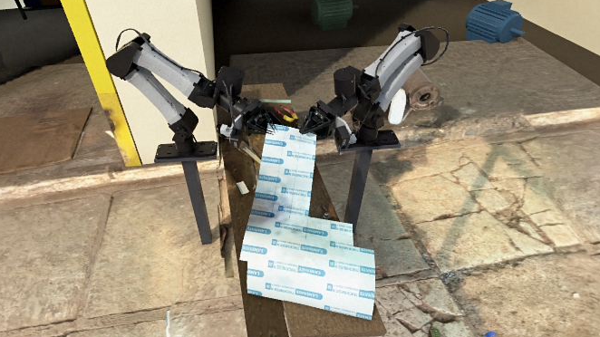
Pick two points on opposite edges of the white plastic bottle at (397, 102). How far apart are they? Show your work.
True span ≈ 19.7 cm
Edge pixels: (393, 124), (401, 89)
Apparent span = √((401 - 393)² + (124 - 89)²) = 36 px
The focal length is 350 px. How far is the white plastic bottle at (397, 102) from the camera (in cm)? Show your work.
Depth = focal length · true span / apparent span = 350 · 19.7 / 36 = 191.5 cm
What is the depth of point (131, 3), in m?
1.31
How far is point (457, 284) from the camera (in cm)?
129.5
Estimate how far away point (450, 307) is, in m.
1.24
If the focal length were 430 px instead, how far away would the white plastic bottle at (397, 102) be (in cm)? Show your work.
Depth = focal length · true span / apparent span = 430 · 19.7 / 36 = 235.3 cm
